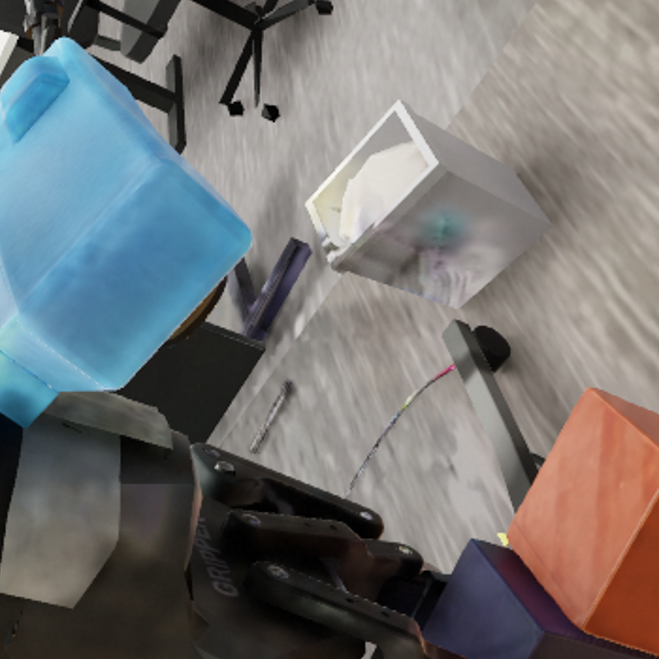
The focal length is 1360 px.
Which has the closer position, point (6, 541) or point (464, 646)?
point (6, 541)

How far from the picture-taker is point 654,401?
2212 mm

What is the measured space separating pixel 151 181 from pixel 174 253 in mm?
12

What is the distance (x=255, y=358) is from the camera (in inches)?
57.03

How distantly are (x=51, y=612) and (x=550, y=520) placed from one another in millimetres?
142

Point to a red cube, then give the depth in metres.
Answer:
(648, 518), 0.323 metres

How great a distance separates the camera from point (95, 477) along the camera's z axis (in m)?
0.28

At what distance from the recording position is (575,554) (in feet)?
1.12

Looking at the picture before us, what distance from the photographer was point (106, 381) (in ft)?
0.77

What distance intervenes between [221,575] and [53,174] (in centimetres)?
10.0

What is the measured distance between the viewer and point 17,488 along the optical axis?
0.27 metres

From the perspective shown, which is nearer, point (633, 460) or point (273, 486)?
point (633, 460)

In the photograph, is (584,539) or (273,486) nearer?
(584,539)

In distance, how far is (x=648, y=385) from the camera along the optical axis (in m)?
2.24

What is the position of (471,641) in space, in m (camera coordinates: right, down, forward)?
(0.037, 0.081, 0.349)

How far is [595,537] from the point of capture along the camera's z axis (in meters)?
0.34

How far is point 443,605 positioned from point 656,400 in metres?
1.91

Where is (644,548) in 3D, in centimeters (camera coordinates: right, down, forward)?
(7.7, 5.4, 32.6)
